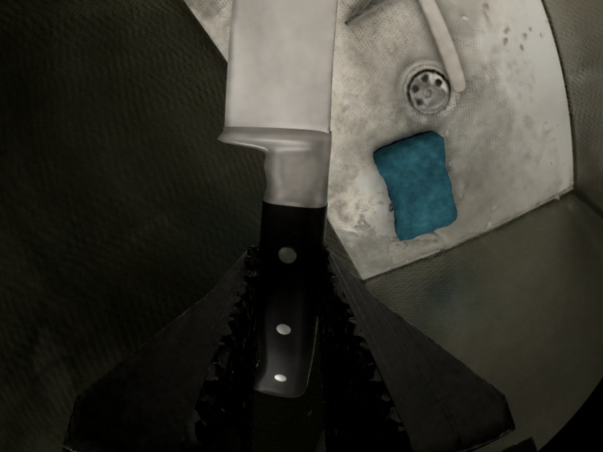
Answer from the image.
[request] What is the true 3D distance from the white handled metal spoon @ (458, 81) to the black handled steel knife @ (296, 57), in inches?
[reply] 8.8 inches
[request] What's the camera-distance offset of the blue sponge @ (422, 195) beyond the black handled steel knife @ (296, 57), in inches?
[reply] 7.7 inches
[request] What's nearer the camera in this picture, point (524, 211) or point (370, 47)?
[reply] point (370, 47)
